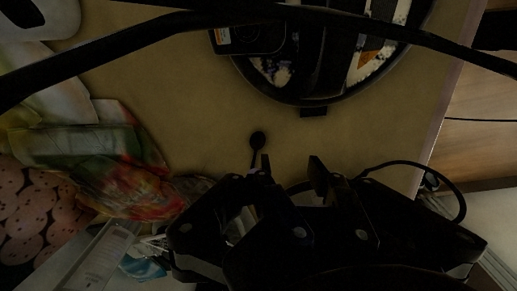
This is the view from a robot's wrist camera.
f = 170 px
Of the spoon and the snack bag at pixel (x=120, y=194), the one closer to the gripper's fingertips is the spoon.
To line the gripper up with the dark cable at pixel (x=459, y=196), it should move 28.7cm to the right and 9.1cm down.
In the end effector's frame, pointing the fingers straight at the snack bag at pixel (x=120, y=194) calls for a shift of 30.4cm to the left and 13.2cm down.
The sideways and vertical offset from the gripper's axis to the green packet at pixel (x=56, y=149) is 37.5cm to the left and 2.9cm down.
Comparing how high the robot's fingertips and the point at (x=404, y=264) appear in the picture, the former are higher.
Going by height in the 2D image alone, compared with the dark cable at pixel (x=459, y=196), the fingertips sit higher.
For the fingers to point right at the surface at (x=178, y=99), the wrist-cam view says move up.
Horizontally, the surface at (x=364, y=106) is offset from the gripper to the right.
